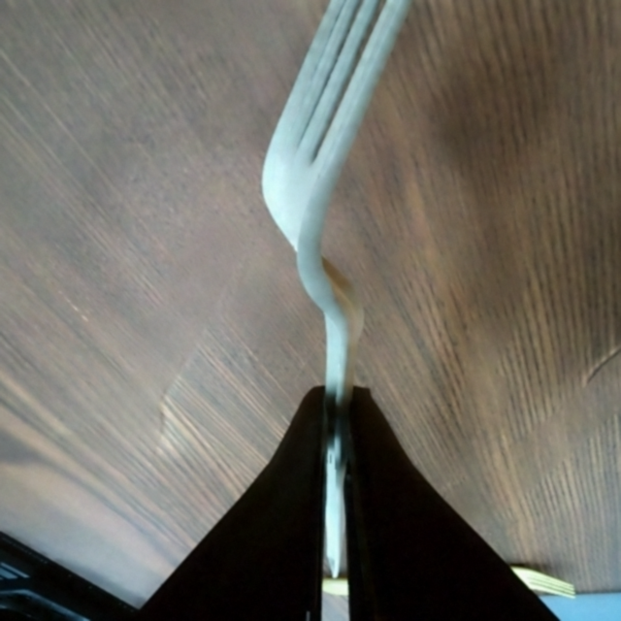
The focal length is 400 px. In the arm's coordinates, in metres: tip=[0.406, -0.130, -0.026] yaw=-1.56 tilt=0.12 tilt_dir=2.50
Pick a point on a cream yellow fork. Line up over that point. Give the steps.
Cream yellow fork: pixel (539, 579)
Spot straight below the gripper: (347, 292)
Error right in the image ≈ 0.121 m
Error up in the image ≈ -0.193 m
Image right, in the arm's axes = (cos(yaw), sin(yaw)) = (cos(-1.56), sin(-1.56)) = (0.011, -1.000)
Image up, in the arm's axes = (-sin(yaw), cos(yaw)) = (1.000, 0.011)
Move = error right · image right + error up · image up = 0.121 · (0.011, -1.000) + (-0.193) · (1.000, 0.011) = (-0.192, -0.123) m
Target = tip + move = (0.406, -0.130) + (-0.192, -0.123) = (0.214, -0.253) m
Length of the move = √((-0.192)² + (-0.123)²) = 0.228 m
Lined up before the move (within 0.02 m)? 0.228 ≥ 0.02, so no
